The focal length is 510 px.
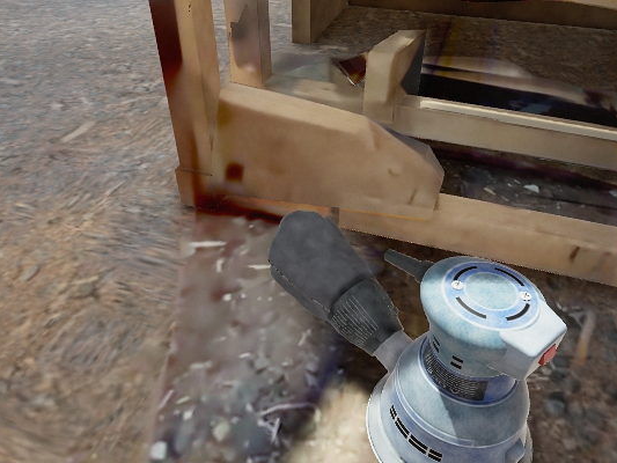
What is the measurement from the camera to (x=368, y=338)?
1.316 ft

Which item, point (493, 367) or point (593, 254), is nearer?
point (493, 367)

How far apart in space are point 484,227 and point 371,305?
0.162 m

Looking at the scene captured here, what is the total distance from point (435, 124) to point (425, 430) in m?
0.409

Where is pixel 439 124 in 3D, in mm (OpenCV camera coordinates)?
(163, -134, 630)

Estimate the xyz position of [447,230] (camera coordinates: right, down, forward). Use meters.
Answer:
(0.139, -0.001, 0.506)

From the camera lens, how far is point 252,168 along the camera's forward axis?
1.719ft

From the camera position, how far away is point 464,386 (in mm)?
311

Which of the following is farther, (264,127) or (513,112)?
(513,112)

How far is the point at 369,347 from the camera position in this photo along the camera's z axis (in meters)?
0.404

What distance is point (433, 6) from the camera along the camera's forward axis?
3.946 feet

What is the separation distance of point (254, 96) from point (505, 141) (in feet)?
1.069

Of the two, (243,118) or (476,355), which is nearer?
(476,355)

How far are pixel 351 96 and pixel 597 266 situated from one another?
0.348 meters

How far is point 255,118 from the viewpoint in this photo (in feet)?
1.597

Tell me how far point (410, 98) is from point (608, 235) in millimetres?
290

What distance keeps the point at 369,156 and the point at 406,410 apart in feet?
0.766

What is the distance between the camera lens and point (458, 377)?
0.310m

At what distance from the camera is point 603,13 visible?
110.3 cm

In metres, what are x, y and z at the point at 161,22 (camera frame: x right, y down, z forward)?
(-0.139, -0.198, 0.479)

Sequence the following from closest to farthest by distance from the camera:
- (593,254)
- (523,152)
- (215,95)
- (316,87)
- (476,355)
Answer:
(476,355), (593,254), (215,95), (523,152), (316,87)

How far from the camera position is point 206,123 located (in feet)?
1.754

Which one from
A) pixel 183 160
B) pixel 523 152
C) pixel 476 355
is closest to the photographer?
pixel 476 355
